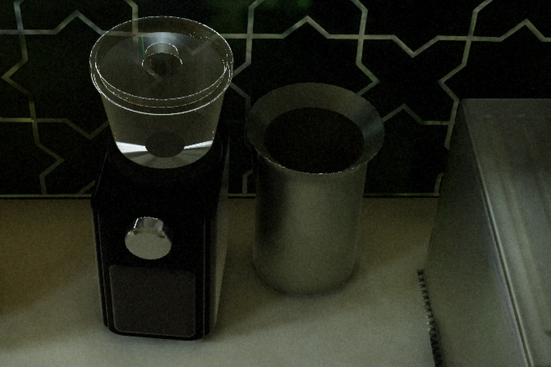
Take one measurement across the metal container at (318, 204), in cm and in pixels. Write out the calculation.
Real size: about 21.0 cm
Edge pixels: (312, 83), (324, 292)
Apparent size = sqrt((324 - 312)^2 + (292 - 83)^2) = 209 px
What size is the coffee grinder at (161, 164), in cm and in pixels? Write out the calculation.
Real size: about 30.2 cm
Edge pixels: (161, 16), (161, 339)
Apparent size = 339 - 16 = 323 px
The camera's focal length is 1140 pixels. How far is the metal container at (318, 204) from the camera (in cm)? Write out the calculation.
Distance from the camera = focal length * real size / apparent size = 1140 * 21.0 / 209 = 114.5 cm
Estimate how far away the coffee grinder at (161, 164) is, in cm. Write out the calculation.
Distance from the camera = focal length * real size / apparent size = 1140 * 30.2 / 323 = 106.6 cm
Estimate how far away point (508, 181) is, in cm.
91.8
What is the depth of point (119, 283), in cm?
104.1
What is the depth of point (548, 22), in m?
1.110
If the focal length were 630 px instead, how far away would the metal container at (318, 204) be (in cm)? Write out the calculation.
Distance from the camera = focal length * real size / apparent size = 630 * 21.0 / 209 = 63.3 cm
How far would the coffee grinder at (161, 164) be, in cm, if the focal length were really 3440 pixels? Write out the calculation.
Distance from the camera = focal length * real size / apparent size = 3440 * 30.2 / 323 = 321.6 cm
